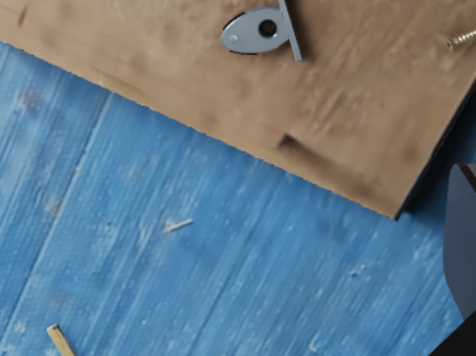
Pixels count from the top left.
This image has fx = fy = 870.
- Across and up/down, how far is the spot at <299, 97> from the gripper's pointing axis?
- 0.036 meters right, then 0.062 meters down
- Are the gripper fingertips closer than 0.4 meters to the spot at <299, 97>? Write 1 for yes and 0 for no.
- 1
